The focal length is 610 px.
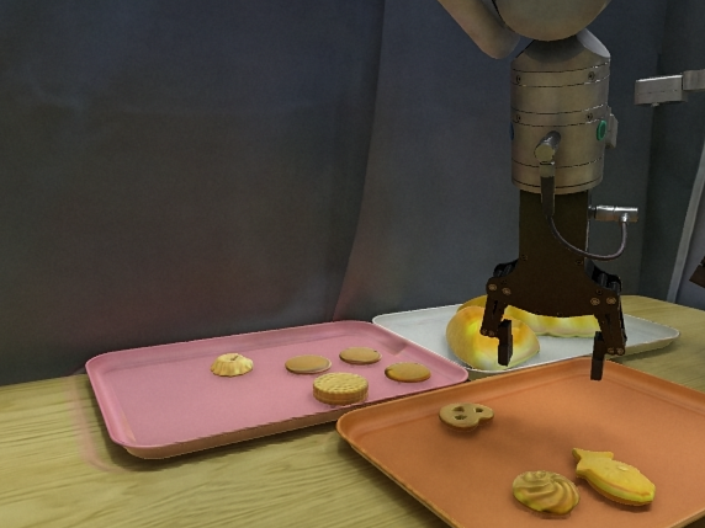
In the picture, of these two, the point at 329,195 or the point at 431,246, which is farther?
the point at 431,246

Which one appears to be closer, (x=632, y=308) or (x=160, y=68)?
(x=160, y=68)

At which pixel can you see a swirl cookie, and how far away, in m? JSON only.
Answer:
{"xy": [552, 486], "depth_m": 0.365}

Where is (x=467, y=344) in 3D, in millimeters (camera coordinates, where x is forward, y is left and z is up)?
(600, -113, -79)

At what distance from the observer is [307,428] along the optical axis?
47.2cm

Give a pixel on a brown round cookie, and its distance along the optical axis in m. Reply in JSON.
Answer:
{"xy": [364, 352], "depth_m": 0.615}

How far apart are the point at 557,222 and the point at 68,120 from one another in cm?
40.9

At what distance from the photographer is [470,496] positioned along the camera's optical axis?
37.5 cm

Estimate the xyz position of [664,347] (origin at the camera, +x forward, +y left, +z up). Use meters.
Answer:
(0.682, -0.351, -0.094)

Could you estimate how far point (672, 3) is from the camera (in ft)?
2.98

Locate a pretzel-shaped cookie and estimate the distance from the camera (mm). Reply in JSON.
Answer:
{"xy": [459, 419], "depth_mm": 472}

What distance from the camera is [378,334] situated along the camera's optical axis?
2.227 feet

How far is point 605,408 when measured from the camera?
20.06 inches

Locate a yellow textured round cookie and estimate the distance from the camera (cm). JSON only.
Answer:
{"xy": [344, 389], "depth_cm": 50.8}

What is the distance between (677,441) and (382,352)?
28.6 cm

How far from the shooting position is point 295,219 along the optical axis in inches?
26.68

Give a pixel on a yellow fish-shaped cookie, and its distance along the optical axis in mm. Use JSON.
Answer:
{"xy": [597, 465], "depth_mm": 389}

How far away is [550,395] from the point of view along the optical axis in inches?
21.03

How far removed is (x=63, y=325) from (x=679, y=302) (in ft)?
2.70

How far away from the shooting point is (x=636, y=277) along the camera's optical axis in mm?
941

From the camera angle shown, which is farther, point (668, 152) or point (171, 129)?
point (668, 152)

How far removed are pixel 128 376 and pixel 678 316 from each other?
0.69 meters
